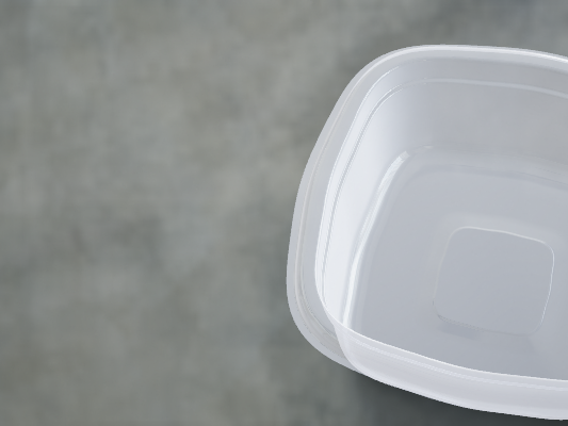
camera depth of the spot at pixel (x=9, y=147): 79.4 centimeters
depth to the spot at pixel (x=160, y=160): 78.4 centimeters
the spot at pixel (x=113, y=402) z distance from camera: 71.9 centimeters
